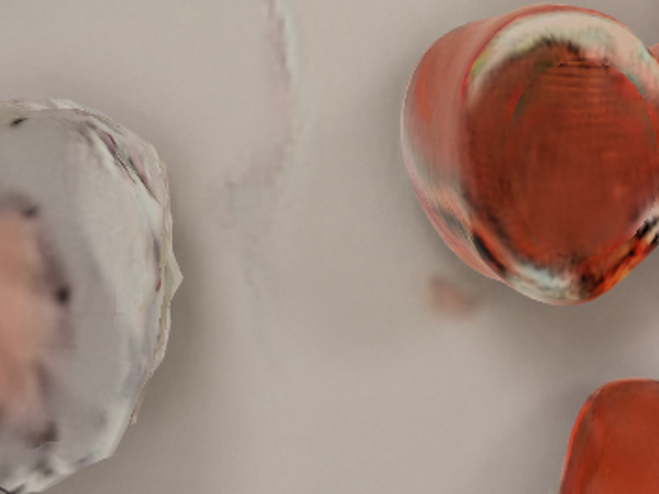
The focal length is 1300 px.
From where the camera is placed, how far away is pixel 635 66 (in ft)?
0.505

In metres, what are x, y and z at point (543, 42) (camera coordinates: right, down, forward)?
(0.025, -0.024, 0.153)

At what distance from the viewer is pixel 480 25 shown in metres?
0.171

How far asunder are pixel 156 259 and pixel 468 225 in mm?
37

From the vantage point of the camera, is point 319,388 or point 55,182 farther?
point 319,388

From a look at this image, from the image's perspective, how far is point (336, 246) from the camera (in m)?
0.186

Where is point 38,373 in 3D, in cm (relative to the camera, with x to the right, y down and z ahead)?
(-3.3, 1.4, 14.8)

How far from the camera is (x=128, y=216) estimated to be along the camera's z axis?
0.146m

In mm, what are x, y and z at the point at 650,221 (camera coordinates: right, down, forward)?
(38, -3, 152)

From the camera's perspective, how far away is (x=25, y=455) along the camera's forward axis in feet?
0.489

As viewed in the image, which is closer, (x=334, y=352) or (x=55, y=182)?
(x=55, y=182)

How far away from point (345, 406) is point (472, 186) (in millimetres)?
49

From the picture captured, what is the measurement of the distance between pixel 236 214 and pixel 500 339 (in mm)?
42

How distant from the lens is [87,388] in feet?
0.487

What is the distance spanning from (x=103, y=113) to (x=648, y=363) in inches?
3.38

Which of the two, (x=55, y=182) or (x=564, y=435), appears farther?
(x=564, y=435)

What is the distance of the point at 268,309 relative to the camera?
187 millimetres

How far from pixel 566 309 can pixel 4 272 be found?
82mm

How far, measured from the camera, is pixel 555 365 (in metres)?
0.188

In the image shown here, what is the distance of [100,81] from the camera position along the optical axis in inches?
7.22
